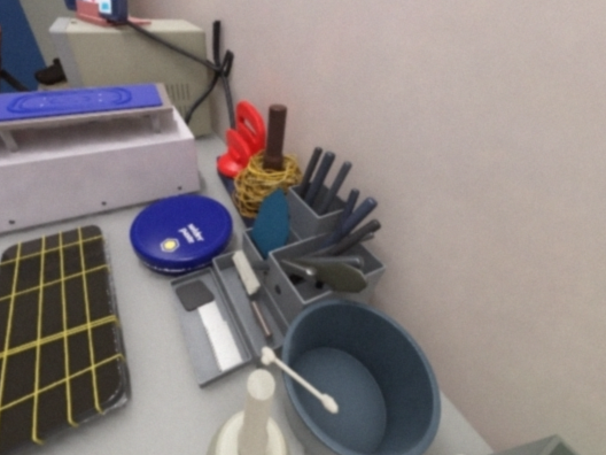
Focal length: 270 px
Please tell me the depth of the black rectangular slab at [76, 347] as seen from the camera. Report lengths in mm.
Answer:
149
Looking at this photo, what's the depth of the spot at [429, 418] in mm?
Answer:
138
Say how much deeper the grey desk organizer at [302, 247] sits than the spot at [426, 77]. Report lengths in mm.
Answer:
52
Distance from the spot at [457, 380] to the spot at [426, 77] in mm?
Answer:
184
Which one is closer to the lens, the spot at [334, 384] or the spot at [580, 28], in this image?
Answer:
spot at [580, 28]
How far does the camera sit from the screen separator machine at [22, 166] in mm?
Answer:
191
